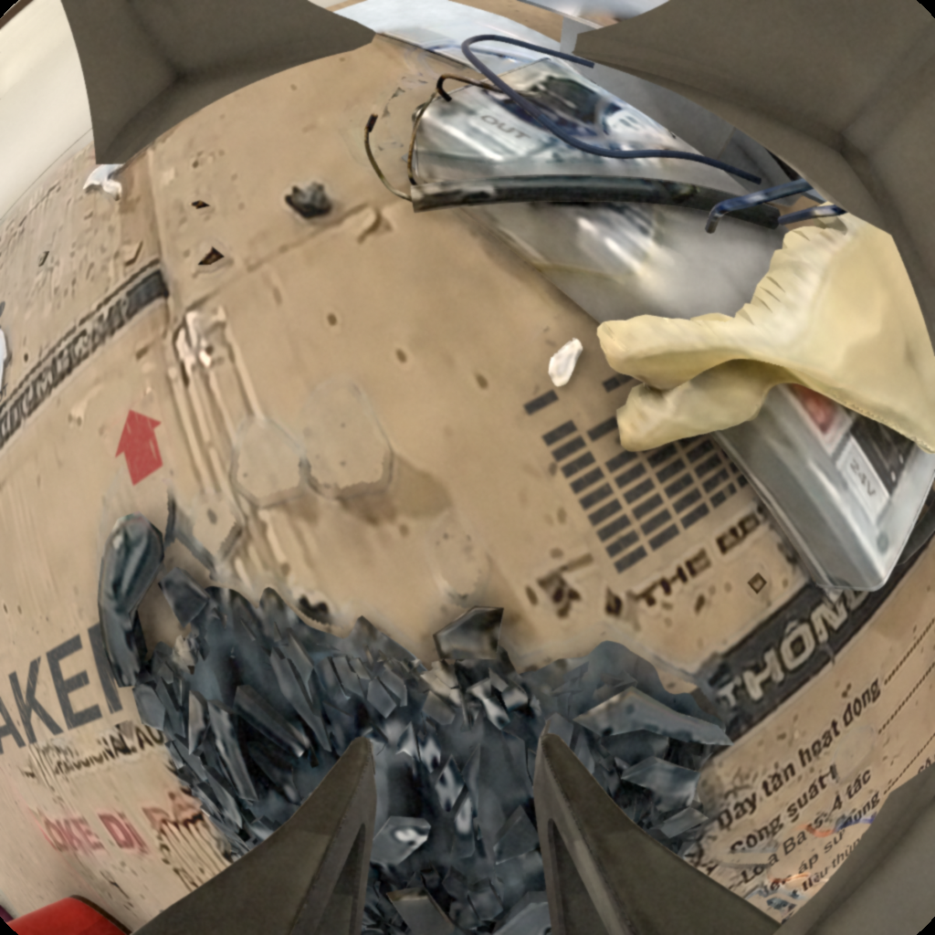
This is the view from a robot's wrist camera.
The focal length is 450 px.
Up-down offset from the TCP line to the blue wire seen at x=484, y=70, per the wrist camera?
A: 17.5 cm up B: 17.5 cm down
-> A
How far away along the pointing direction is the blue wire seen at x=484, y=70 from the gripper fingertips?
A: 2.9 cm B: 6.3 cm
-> B
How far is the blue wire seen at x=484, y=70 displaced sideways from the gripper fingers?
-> 0.9 cm to the right.
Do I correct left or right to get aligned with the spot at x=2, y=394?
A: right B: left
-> B
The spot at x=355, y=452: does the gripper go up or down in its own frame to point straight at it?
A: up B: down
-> A
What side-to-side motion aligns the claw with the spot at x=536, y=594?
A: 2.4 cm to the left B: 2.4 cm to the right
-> B
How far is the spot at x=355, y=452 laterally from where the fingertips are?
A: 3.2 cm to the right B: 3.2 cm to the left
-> B
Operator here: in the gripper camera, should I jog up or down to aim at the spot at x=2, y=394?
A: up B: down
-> A
